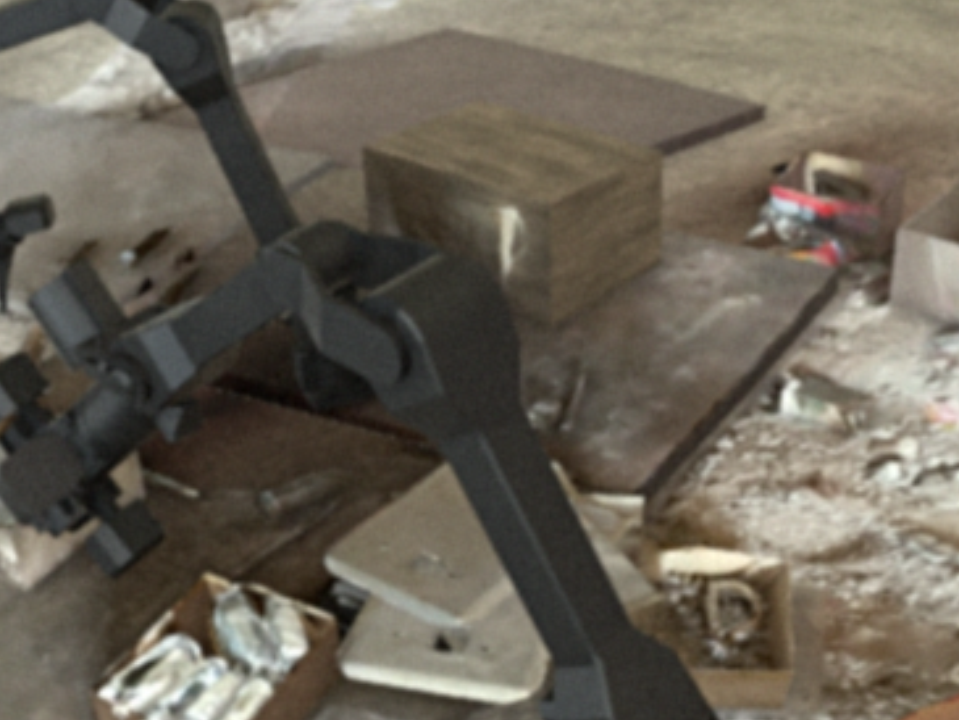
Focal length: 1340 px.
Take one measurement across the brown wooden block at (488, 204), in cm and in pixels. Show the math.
Real size: about 35.1 cm
Opposite edges: (362, 168), (661, 254)
Size in pixels = sqrt((661 - 362)^2 + (254 - 168)^2) = 311 px
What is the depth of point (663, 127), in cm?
190.1
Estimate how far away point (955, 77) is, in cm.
215.9
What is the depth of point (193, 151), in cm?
188.0
